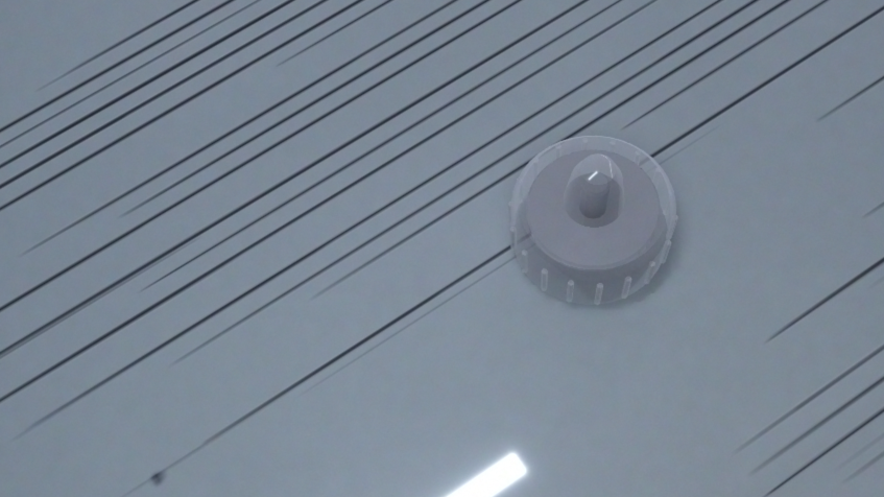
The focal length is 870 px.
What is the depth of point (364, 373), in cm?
16.3
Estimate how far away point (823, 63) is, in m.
0.18
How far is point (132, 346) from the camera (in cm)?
16.7
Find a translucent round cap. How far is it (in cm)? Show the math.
Position in the image: (567, 237)
Endpoints: (564, 300), (618, 139)
Apparent span = √((618 − 564)² + (300 − 139)²) = 170 px
Physical span ≈ 3.1 cm
Depth = focal length × physical span / apparent span = 870 × 3.1 / 170 = 15.9 cm
